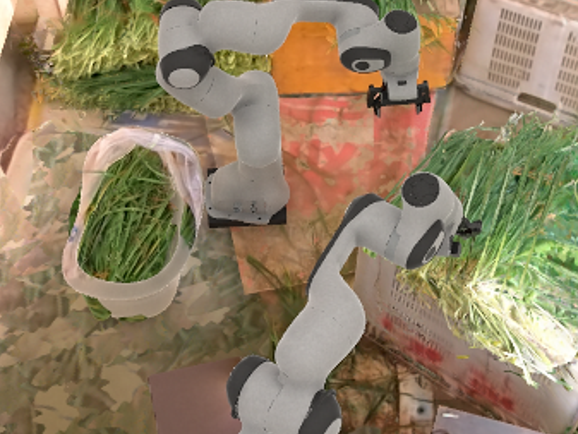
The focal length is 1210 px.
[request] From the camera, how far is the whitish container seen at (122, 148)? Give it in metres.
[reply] About 2.8 m.
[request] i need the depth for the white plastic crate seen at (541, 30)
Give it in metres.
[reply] About 3.1 m.
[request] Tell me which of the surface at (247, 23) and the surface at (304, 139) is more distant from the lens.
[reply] The surface at (304, 139).
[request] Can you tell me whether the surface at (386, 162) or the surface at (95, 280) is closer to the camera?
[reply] The surface at (95, 280).
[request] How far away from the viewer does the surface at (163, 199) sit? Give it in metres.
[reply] About 2.9 m.
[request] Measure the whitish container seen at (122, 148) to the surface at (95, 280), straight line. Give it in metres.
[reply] About 0.3 m.
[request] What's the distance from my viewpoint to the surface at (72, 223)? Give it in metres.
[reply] About 2.8 m.
